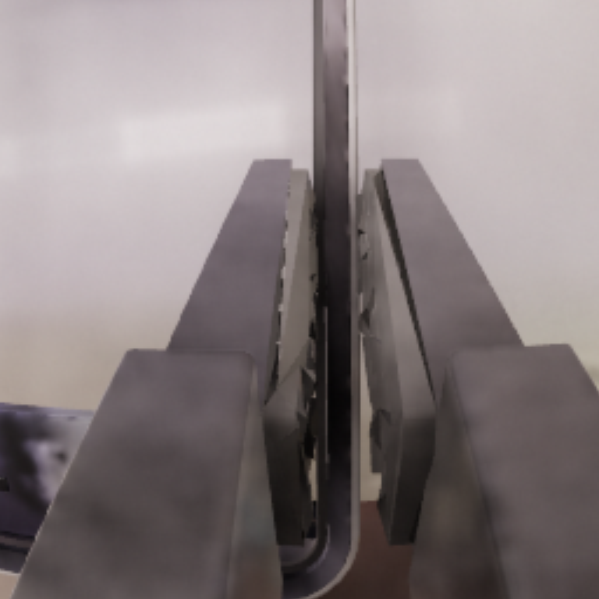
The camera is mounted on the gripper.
the point at [354, 164] distance from lens (cm): 6.7
the point at [188, 162] distance from lens (cm): 12.4
the point at [104, 193] distance from lens (cm): 12.5
the point at [410, 162] distance from lens (cm): 6.5
the point at [277, 73] distance from lens (cm): 12.2
the point at [310, 15] distance from lens (cm): 12.1
the point at [410, 162] to the point at [104, 193] straight line (cm): 8.2
